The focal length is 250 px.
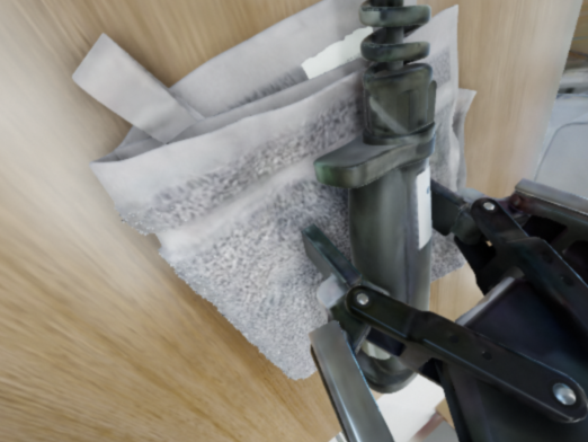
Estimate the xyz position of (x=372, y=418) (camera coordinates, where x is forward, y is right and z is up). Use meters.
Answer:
(0.062, 0.021, -0.053)

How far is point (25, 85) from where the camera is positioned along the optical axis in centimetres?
8.7

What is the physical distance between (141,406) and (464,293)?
34.6 centimetres

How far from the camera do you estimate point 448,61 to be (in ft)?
0.420

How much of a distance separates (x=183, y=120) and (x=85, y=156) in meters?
0.037

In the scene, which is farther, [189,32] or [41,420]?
[41,420]

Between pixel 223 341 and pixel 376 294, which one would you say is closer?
pixel 376 294

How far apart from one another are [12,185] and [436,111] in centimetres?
18.3

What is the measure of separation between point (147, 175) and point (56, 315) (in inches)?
3.21

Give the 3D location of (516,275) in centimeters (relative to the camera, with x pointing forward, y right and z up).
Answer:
(9.7, 9.3, -2.3)

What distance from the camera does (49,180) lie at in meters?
0.096

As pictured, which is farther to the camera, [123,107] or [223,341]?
[223,341]

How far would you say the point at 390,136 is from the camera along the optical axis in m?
0.096

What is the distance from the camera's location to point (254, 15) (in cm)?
10.5

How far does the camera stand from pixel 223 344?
0.518 ft

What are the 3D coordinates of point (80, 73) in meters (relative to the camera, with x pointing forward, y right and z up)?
(0.076, -0.057, 0.039)

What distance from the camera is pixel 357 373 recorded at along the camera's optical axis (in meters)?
0.069

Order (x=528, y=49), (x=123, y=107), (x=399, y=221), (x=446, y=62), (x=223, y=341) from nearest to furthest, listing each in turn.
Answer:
1. (x=123, y=107)
2. (x=399, y=221)
3. (x=446, y=62)
4. (x=223, y=341)
5. (x=528, y=49)

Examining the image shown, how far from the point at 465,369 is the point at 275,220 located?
91 millimetres

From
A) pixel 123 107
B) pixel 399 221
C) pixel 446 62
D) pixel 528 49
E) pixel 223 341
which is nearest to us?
pixel 123 107

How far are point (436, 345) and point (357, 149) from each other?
0.075m

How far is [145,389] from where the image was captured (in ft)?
0.475

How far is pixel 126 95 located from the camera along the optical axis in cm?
8.0
